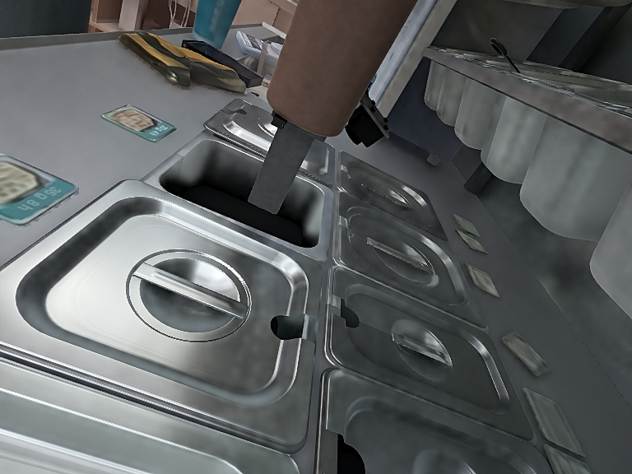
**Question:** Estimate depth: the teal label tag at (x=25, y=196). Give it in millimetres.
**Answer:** ~218 mm

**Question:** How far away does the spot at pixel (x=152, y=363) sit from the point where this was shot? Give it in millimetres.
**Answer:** ~182 mm

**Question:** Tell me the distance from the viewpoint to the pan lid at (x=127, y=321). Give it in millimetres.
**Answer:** ~194 mm

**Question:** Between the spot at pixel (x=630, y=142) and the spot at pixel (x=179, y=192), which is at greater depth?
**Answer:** The spot at pixel (x=179, y=192)

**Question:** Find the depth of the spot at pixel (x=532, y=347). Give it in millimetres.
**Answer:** ~373 mm

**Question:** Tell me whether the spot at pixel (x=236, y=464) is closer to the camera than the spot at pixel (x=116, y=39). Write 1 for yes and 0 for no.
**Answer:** 1

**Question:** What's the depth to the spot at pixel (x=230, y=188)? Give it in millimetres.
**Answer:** ~446 mm

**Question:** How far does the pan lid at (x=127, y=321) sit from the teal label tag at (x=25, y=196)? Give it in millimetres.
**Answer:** ~106 mm

